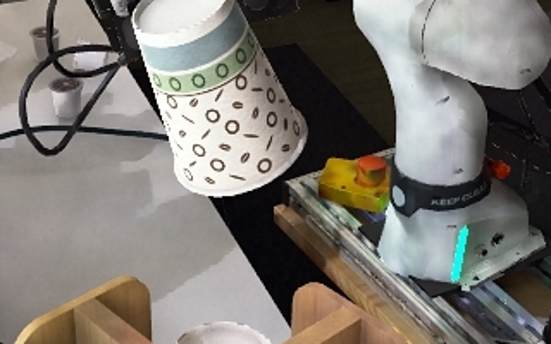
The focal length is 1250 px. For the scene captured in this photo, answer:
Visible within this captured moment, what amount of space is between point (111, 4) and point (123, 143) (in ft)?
3.201

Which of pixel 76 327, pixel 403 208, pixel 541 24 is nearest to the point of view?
pixel 76 327

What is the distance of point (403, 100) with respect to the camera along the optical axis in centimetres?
150.7

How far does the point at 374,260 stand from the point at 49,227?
42.3 cm

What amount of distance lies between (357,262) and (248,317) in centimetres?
29.2

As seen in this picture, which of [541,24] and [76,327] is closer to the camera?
[76,327]

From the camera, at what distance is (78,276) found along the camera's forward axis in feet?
4.856

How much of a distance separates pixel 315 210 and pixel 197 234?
0.240 m

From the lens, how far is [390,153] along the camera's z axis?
1864 mm

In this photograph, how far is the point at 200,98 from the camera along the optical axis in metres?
0.719

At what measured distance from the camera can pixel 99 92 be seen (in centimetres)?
96.7

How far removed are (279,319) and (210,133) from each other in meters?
0.716

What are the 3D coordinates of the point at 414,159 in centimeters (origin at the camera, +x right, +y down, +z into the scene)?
(16.9, -1.6, 153.5)

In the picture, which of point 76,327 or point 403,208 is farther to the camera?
point 403,208

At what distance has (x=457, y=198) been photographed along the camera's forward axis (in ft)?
5.081

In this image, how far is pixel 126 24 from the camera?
907 mm

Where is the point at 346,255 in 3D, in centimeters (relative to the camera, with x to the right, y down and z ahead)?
(9.6, 11.2, 169.3)

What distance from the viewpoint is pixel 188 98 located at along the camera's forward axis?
72.0 cm

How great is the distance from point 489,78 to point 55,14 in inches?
36.49

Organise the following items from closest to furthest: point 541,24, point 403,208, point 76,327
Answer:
point 76,327, point 541,24, point 403,208

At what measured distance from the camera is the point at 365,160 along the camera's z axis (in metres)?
1.732

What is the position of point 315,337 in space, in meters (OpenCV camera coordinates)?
(0.022, 0.089, 0.675)
